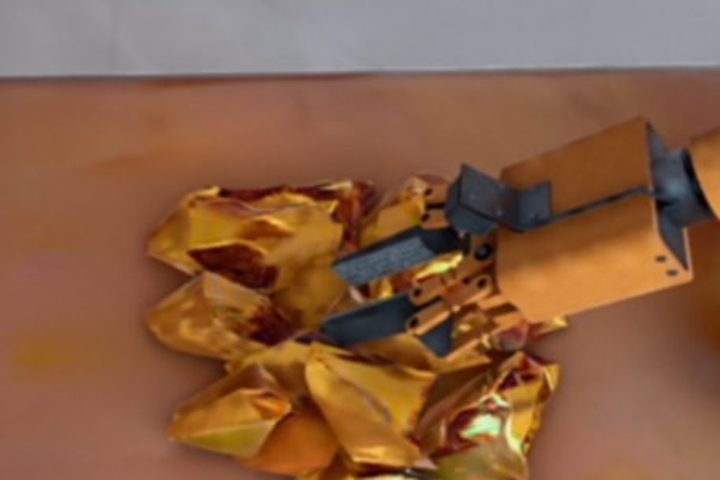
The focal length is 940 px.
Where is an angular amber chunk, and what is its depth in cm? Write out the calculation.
Pixel: (226, 417)
Opposite edges: (202, 446), (269, 375)
Apparent size = √((269 - 202)² + (446 - 375)²) = 98 px
Physical size ≈ 5.5 cm
Distance = focal length × physical size / apparent size = 940 × 5.5 / 98 = 52.8 cm
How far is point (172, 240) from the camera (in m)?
0.640
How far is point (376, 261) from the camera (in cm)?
55.4
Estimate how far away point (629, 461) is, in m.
0.551
